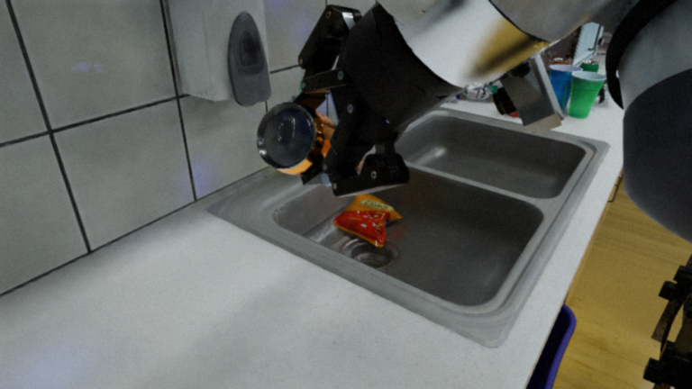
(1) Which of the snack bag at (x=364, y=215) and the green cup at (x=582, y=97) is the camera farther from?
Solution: The green cup
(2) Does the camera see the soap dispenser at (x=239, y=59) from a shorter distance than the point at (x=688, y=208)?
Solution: No
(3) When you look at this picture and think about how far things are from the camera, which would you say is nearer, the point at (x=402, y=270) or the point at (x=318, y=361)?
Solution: The point at (x=318, y=361)
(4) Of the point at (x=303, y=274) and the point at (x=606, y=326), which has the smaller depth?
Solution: The point at (x=303, y=274)
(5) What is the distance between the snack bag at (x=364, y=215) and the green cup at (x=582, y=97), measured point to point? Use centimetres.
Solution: Approx. 76.0 centimeters
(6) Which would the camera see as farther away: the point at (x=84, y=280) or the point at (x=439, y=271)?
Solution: The point at (x=439, y=271)
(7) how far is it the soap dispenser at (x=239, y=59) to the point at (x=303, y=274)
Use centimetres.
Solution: Approx. 34.5 centimeters
